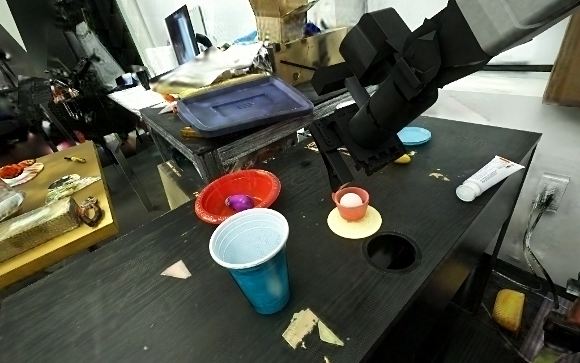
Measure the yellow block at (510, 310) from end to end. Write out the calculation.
Real size: about 16.6 cm
Edge pixels: (505, 335), (515, 290)
Apparent size = sqrt((515 - 505)^2 + (335 - 290)^2) = 46 px
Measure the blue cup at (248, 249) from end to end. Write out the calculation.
Real size: about 12.3 cm
Edge pixels: (248, 209), (250, 303)
Apparent size = sqrt((250 - 248)^2 + (303 - 209)^2) = 94 px
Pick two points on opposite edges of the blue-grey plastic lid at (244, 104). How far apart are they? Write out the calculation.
Real size: about 37.8 cm
Edge pixels: (181, 120), (301, 91)
Apparent size = sqrt((301 - 181)^2 + (120 - 91)^2) = 123 px
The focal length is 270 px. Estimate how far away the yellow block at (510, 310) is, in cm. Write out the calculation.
Distance from the camera = focal length * real size / apparent size = 270 * 16.6 / 46 = 97.4 cm
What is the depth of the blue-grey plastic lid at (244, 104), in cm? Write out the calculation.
Distance from the camera = focal length * real size / apparent size = 270 * 37.8 / 123 = 83.0 cm
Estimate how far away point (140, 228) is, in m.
0.581
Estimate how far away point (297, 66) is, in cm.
105.6
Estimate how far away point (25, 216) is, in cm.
57.0
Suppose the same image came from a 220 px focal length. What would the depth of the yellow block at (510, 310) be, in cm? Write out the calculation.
Distance from the camera = focal length * real size / apparent size = 220 * 16.6 / 46 = 79.4 cm
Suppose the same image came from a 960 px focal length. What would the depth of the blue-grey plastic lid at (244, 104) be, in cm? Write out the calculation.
Distance from the camera = focal length * real size / apparent size = 960 * 37.8 / 123 = 295.0 cm
